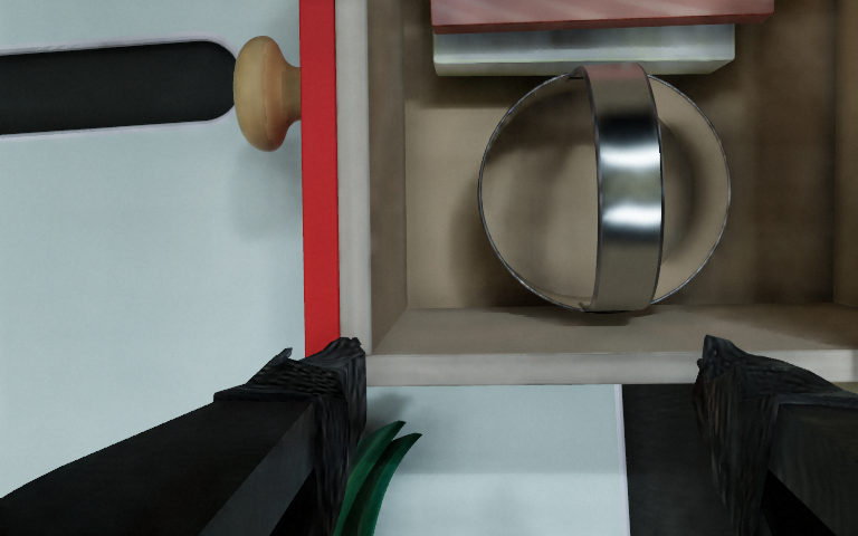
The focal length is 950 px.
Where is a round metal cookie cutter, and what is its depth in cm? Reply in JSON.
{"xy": [623, 86], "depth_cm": 18.1}
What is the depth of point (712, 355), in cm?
13.3
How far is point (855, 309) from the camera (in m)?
0.23
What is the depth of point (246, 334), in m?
0.26
